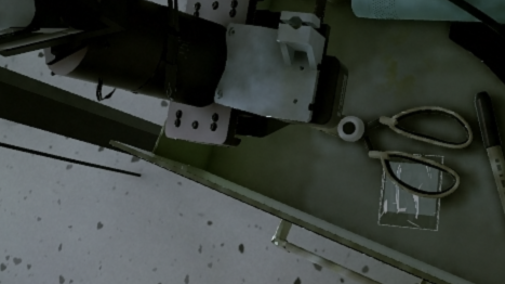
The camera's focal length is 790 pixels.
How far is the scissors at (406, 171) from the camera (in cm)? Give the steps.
True size ≈ 3.1 cm
Opposite edges: (401, 188), (413, 155)
Size in the image = √((413 - 401)² + (188 - 155)²) = 35 px
Depth = focal length × true size / size in the image = 790 × 3.1 / 35 = 70.0 cm
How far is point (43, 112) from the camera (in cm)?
92.7
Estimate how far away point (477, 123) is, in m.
0.683
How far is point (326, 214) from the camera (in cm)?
71.9
